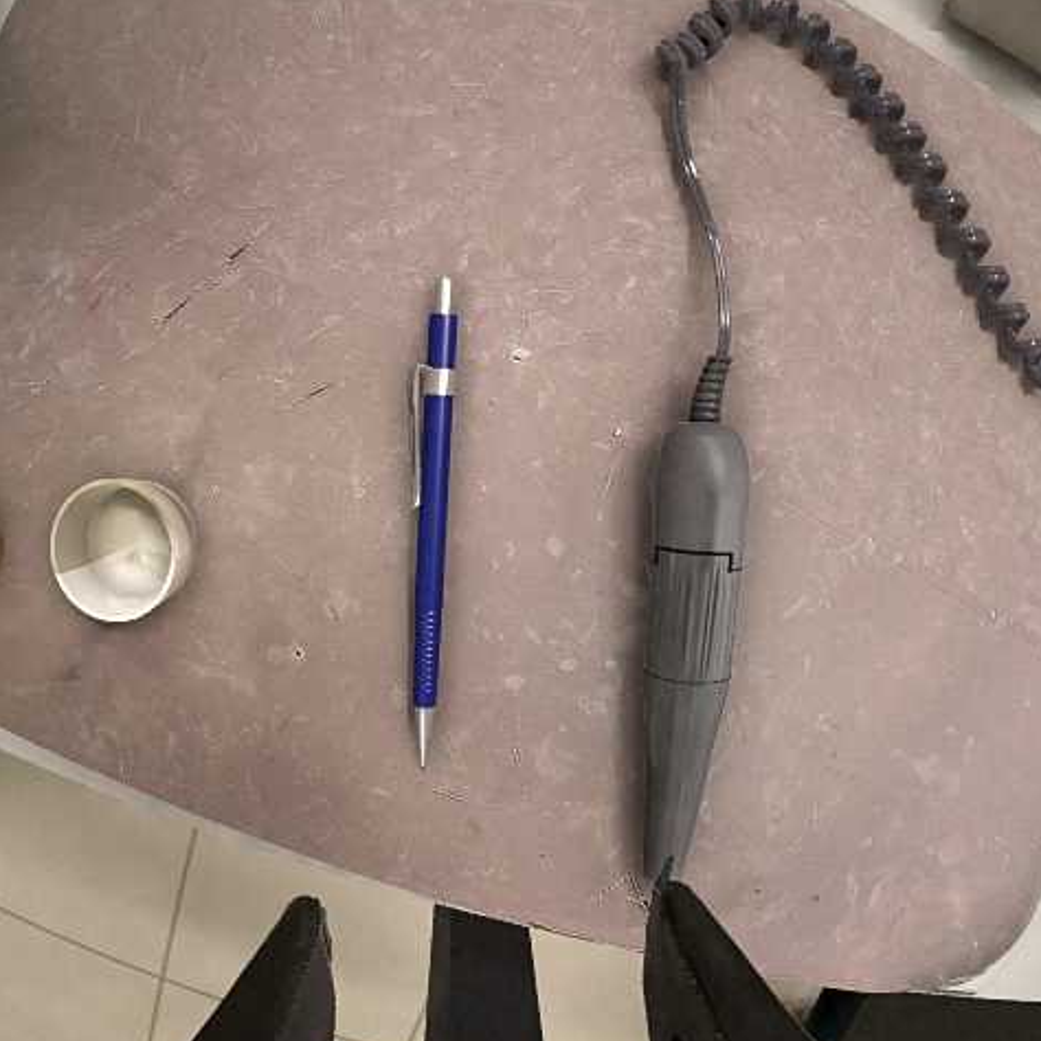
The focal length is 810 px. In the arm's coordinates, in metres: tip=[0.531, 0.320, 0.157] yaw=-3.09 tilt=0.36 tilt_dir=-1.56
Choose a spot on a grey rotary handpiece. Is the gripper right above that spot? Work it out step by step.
Grey rotary handpiece: at (673, 765)
Going straight down, the gripper lands at: (476, 632)
Gap right in the picture ≈ 0.062 m
Gap up in the picture ≈ -0.039 m
Picture right, in the arm's axes = (cos(yaw), sin(yaw)) = (cos(-3.09), sin(-3.09)) = (-0.999, -0.052)
Picture up, in the arm's axes = (-sin(yaw), cos(yaw)) = (0.052, -0.999)
Move = gap right × picture right + gap up × picture up = 0.062 × (-0.999, -0.052) + (-0.039) × (0.052, -0.999) = (-0.064, 0.036) m
New position = tip + move = (0.531, 0.320) + (-0.064, 0.036) = (0.467, 0.356) m
Distance to move = √((-0.064)² + 0.036²) = 0.073 m
Lined up (within 0.02 m)? 0.073 ≥ 0.02, so no
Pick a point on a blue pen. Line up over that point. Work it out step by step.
Blue pen: at (440, 343)
Going straight down, the gripper lands at: (476, 632)
Gap right in the picture ≈ -0.010 m
Gap up in the picture ≈ 0.093 m
Picture right, in the arm's axes = (cos(yaw), sin(yaw)) = (cos(-3.09), sin(-3.09)) = (-0.999, -0.052)
Picture up, in the arm's axes = (-sin(yaw), cos(yaw)) = (0.052, -0.999)
Move = gap right × picture right + gap up × picture up = -0.010 × (-0.999, -0.052) + 0.093 × (0.052, -0.999) = (0.015, -0.092) m
New position = tip + move = (0.531, 0.320) + (0.015, -0.092) = (0.546, 0.228) m
Distance to move = √(0.015² + (-0.092)²) = 0.093 m
Lined up already (within 0.02 m)? 0.093 ≥ 0.02, so no
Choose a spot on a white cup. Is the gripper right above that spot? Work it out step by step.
White cup: at (91, 567)
Going straight down, the gripper lands at: (476, 632)
Gap right in the picture ≈ -0.132 m
Gap up in the picture ≈ 0.024 m
Picture right, in the arm's axes = (cos(yaw), sin(yaw)) = (cos(-3.09), sin(-3.09)) = (-0.999, -0.052)
Picture up, in the arm's axes = (-sin(yaw), cos(yaw)) = (0.052, -0.999)
Move = gap right × picture right + gap up × picture up = -0.132 × (-0.999, -0.052) + 0.024 × (0.052, -0.999) = (0.133, -0.017) m
New position = tip + move = (0.531, 0.320) + (0.133, -0.017) = (0.664, 0.303) m
Distance to move = √(0.133² + (-0.017)²) = 0.134 m
Lined up (within 0.02 m)? 0.134 ≥ 0.02, so no
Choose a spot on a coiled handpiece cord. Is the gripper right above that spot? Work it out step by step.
Coiled handpiece cord: at (690, 58)
Going straight down, the gripper lands at: (476, 632)
Gap right in the picture ≈ 0.073 m
Gap up in the picture ≈ 0.194 m
Picture right, in the arm's axes = (cos(yaw), sin(yaw)) = (cos(-3.09), sin(-3.09)) = (-0.999, -0.052)
Picture up, in the arm's axes = (-sin(yaw), cos(yaw)) = (0.052, -0.999)
Move = gap right × picture right + gap up × picture up = 0.073 × (-0.999, -0.052) + 0.194 × (0.052, -0.999) = (-0.063, -0.198) m
New position = tip + move = (0.531, 0.320) + (-0.063, -0.198) = (0.468, 0.122) m
Distance to move = √((-0.063)² + (-0.198)²) = 0.208 m
Lined up (within 0.02 m)? 0.208 ≥ 0.02, so no
